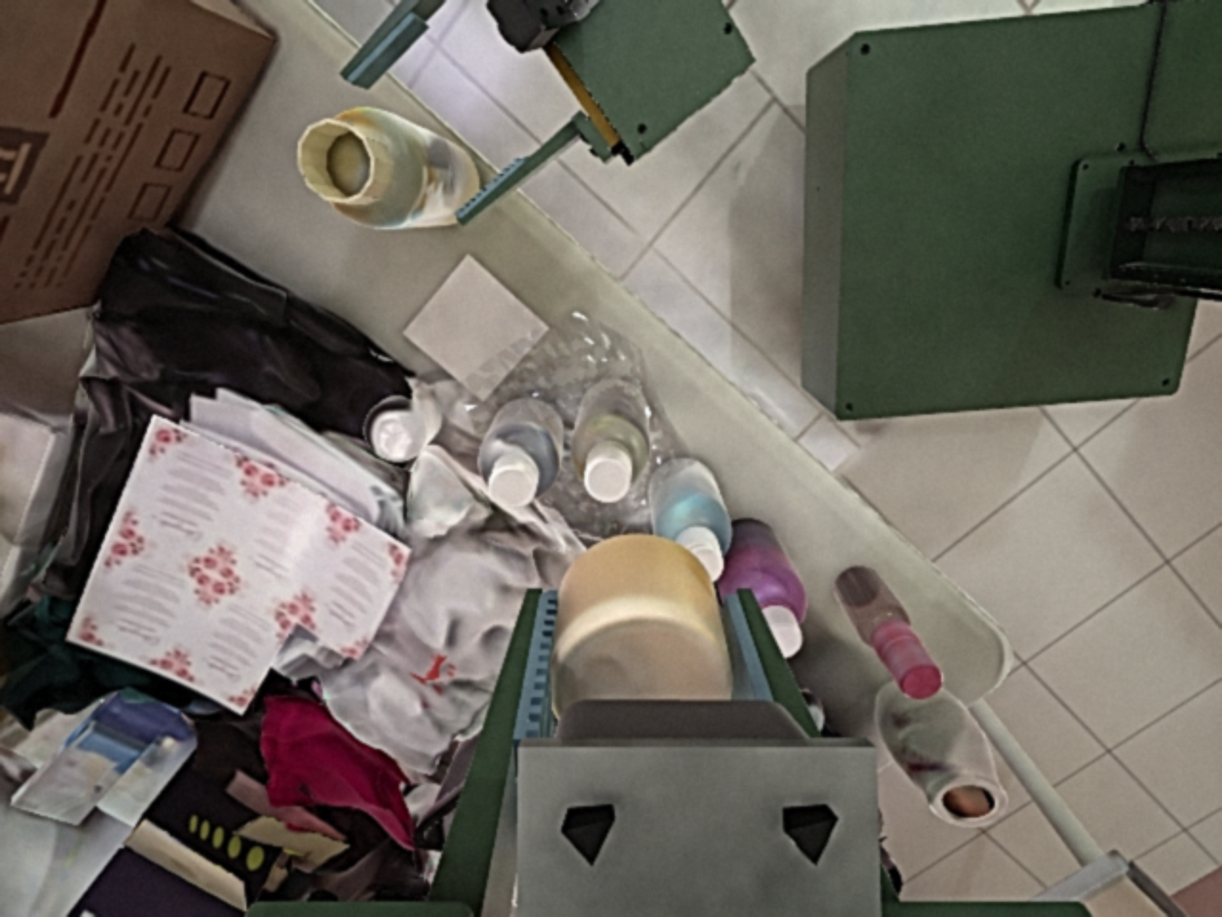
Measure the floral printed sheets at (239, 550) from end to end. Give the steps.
Actual span ≈ 20.8 cm
Edge pixels: (120, 501), (385, 611)
Span in pixels = √((385 − 120)² + (611 − 501)²) = 287 px
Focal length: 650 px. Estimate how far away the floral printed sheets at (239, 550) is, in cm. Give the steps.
Depth = focal length × actual span / span in pixels = 650 × 20.8 / 287 = 47.1 cm
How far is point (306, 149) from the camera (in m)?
0.29
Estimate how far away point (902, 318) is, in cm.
93.8
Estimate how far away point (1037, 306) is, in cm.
93.3
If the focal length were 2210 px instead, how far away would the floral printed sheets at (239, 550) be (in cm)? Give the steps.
Depth = focal length × actual span / span in pixels = 2210 × 20.8 / 287 = 160.2 cm
